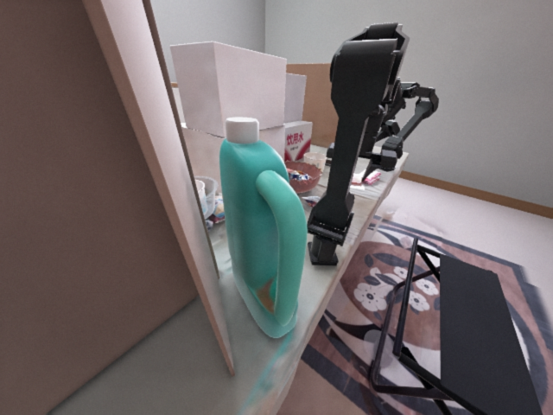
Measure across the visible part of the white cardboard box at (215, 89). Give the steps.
Physical size ≈ 36.3 cm
Opposite edges: (177, 89), (284, 89)
Apparent size = 284 - 177 = 107 px
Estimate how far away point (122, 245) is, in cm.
22.7
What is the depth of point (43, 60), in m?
0.138
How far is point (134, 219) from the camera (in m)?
0.227
